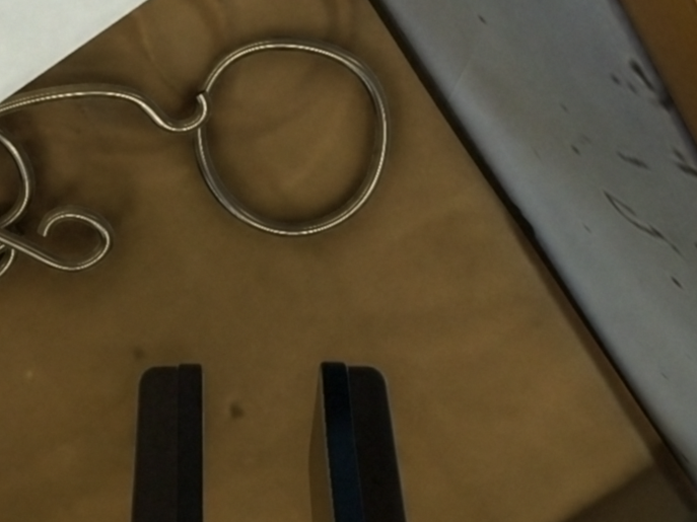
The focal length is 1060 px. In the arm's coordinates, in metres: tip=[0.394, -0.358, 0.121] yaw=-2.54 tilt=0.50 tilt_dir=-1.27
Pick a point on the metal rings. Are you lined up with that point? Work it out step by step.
Metal rings: pixel (359, 71)
Going straight down, the gripper lands at: (186, 258)
Gap right in the picture ≈ 0.027 m
Gap up in the picture ≈ 0.034 m
Picture right, in the arm's axes = (cos(yaw), sin(yaw)) = (cos(-2.54), sin(-2.54)) = (-0.824, -0.566)
Picture up, in the arm's axes = (-sin(yaw), cos(yaw)) = (0.566, -0.824)
Move = gap right * picture right + gap up * picture up = 0.027 * (-0.824, -0.566) + 0.034 * (0.566, -0.824) = (-0.003, -0.043) m
Target = tip + move = (0.394, -0.358) + (-0.003, -0.043) = (0.391, -0.401) m
Distance to move = sqrt((-0.003)^2 + (-0.043)^2) = 0.043 m
Lined up (within 0.02 m)? 0.043 >= 0.02, so no
